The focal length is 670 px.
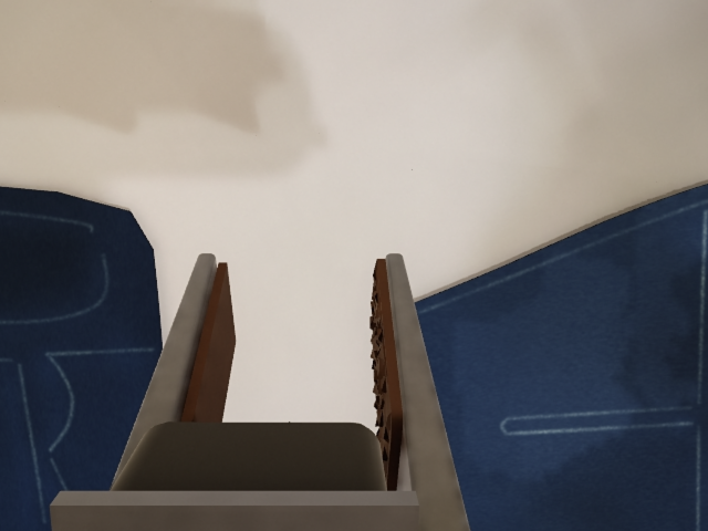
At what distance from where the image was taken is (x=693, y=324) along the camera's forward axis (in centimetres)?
24.9

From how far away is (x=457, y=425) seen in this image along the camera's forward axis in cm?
25.2

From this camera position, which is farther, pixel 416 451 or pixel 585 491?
pixel 585 491

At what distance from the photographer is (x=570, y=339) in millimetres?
248

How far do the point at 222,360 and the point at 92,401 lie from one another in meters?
0.127

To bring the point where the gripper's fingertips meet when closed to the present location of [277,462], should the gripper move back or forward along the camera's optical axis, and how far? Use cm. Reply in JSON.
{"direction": "back", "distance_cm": 10.2}

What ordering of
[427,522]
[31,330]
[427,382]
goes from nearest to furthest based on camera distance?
[427,522] < [427,382] < [31,330]

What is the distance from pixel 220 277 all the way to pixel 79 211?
11.4 cm

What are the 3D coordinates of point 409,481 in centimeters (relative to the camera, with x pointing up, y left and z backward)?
(-3.4, -0.9, -10.4)

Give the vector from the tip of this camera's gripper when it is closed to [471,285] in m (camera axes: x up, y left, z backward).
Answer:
(0.001, -0.055, -0.084)

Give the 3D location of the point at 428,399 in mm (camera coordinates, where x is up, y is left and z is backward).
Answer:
(-23, -13, -116)

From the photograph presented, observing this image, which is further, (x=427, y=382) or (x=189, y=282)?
(x=189, y=282)

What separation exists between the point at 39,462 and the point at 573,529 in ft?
0.677

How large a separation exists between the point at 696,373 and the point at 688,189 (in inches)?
2.69

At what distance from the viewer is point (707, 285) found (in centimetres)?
24.6

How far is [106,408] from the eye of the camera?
24.7 centimetres

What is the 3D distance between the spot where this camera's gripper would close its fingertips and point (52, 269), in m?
0.125

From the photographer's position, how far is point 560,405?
0.828ft

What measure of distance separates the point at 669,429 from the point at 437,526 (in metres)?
0.193

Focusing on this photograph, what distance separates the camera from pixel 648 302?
0.809ft

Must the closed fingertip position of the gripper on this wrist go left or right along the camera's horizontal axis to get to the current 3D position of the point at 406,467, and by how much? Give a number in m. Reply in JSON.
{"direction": "right", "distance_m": 0.021}

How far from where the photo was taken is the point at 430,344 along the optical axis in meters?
0.247

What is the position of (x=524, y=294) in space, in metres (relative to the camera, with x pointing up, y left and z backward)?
(-0.011, -0.062, -0.245)

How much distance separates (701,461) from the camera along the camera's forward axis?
0.258 m

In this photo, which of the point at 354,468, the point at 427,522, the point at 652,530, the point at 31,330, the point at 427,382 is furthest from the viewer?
the point at 652,530

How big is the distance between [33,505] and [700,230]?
26.8 centimetres

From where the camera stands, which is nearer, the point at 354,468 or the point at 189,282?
the point at 354,468
